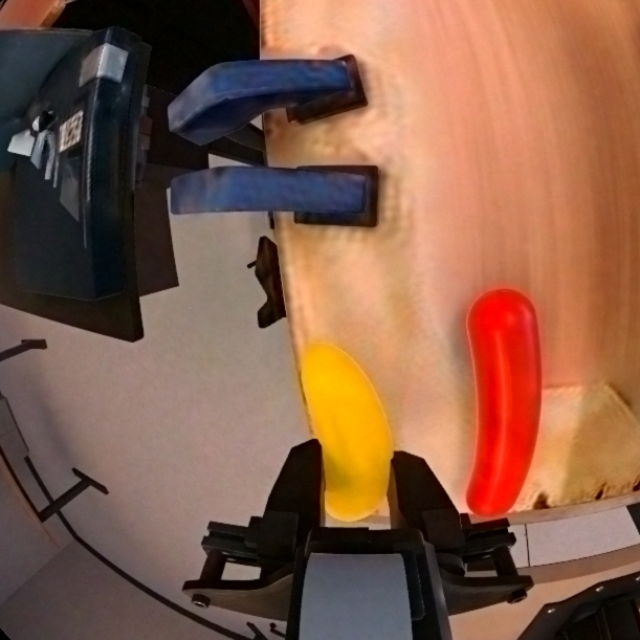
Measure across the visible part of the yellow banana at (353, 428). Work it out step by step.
Actual span ≈ 2.7 cm
Opposite edges: (316, 435), (387, 422)
Span in the image = sqrt((387 - 316)^2 + (435 - 422)^2) = 72 px
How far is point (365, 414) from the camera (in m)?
0.11
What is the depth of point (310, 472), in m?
0.10
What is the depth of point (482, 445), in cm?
11.7
